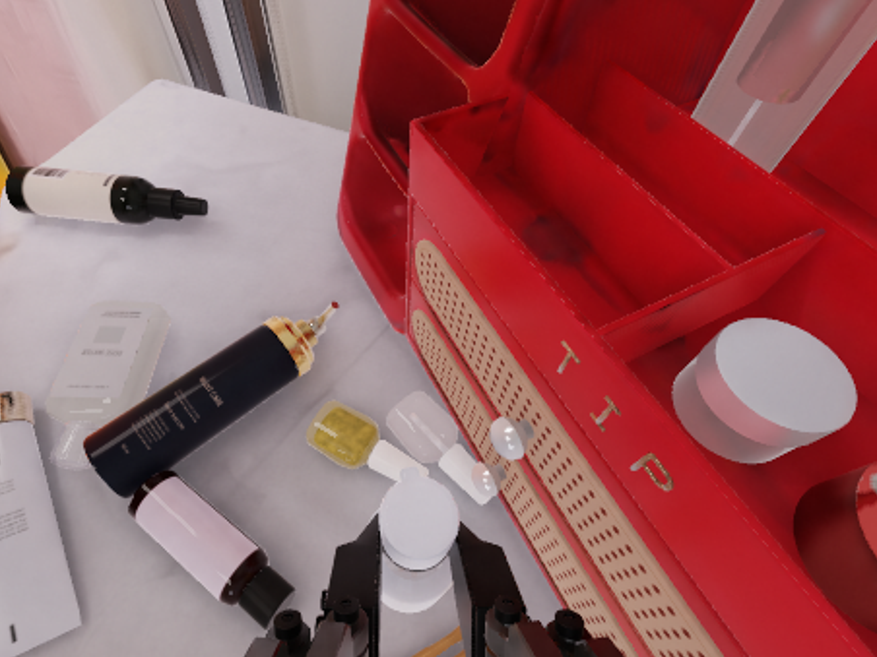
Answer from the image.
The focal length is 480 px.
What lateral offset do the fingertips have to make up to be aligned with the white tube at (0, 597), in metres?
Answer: 0.208 metres left.
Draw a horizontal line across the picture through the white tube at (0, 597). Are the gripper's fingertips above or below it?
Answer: Above.
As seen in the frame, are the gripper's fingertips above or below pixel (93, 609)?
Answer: Above.
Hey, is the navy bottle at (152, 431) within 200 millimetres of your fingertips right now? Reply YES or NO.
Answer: YES.
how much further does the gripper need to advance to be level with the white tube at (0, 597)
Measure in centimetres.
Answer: About 6.3 centimetres.
